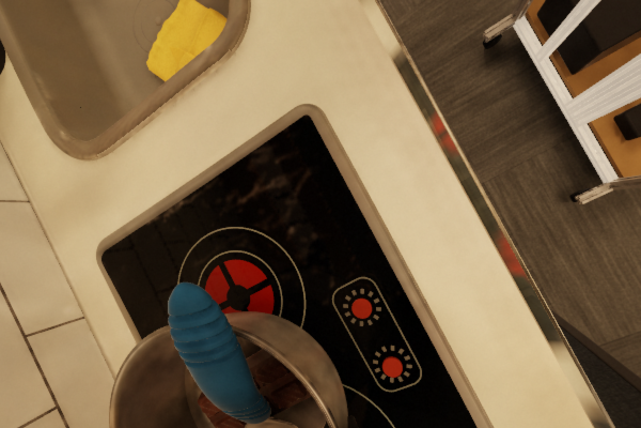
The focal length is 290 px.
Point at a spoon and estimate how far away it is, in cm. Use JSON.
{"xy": [201, 337], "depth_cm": 10.2}
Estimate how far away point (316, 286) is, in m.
0.174
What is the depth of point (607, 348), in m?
0.737
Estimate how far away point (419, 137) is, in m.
0.159
